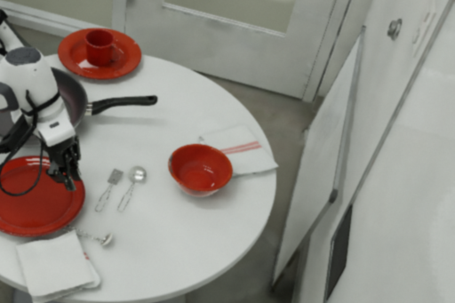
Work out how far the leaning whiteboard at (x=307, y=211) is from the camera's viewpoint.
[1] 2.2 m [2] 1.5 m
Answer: [1] 2.2 m
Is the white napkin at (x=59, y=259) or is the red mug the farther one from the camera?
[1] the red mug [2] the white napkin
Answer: [1] the red mug
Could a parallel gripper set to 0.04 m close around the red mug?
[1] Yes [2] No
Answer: [2] No
